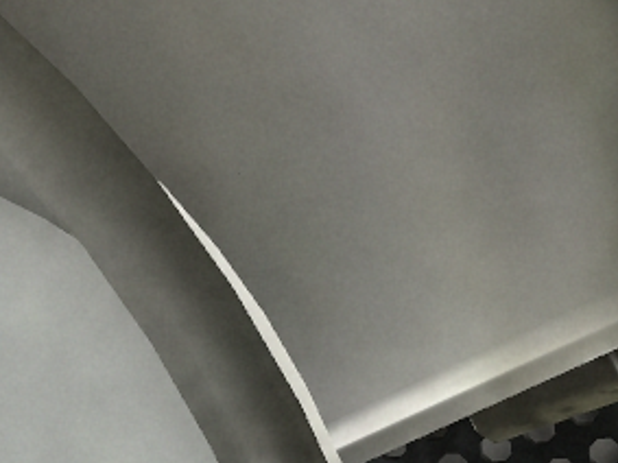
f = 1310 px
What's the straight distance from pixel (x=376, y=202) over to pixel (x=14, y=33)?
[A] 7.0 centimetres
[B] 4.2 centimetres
[A]

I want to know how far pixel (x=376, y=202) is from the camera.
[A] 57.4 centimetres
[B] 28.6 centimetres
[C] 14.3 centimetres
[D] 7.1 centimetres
[C]

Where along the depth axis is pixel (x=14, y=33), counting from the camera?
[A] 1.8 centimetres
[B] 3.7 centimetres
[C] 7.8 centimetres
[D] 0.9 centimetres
[C]

